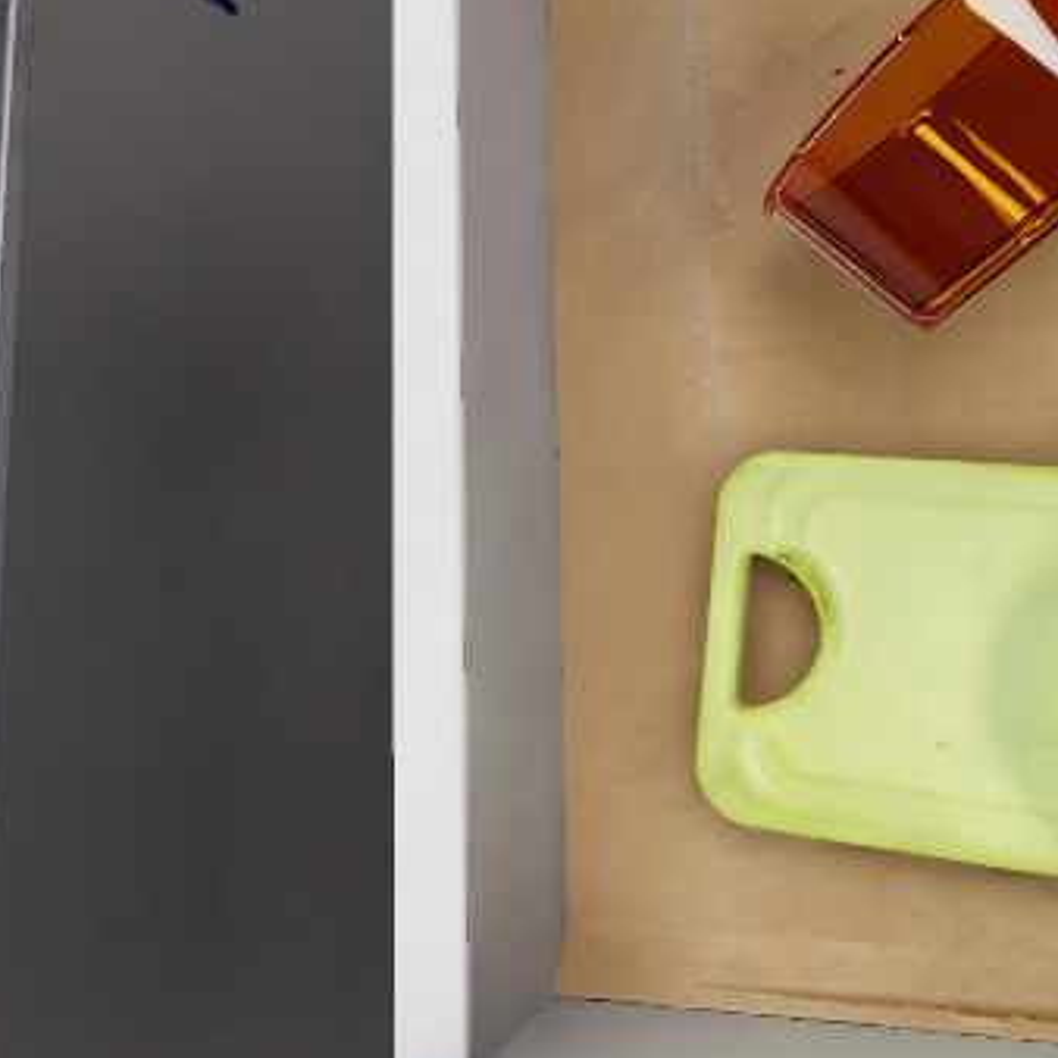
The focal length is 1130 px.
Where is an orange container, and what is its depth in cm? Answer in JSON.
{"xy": [943, 211], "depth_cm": 18.4}
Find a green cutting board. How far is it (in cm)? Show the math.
Location: (1034, 593)
Edge pixels: (998, 866), (1034, 466)
Size in pixels = √((1034 − 998)² + (866 − 466)²) = 402 px
Physical size ≈ 7.8 cm
Distance = focal length × physical size ÷ size in pixels = 1130 × 7.8 ÷ 402 = 21.9 cm
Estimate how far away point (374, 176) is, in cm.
107.3
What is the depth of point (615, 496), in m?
0.259
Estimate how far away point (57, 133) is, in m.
1.228
